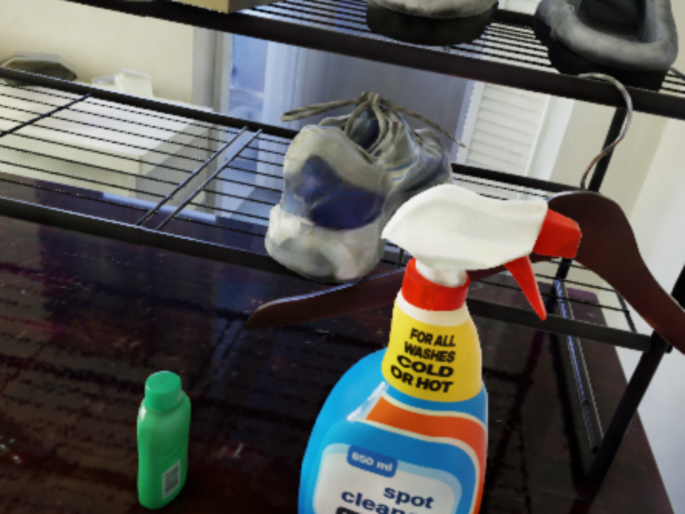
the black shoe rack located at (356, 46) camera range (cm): 38.4
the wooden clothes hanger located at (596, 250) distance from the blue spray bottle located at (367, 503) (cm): 21.7
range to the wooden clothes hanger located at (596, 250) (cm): 40.4
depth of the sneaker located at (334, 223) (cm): 43.6
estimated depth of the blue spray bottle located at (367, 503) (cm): 38.2
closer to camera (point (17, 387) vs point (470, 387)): point (470, 387)
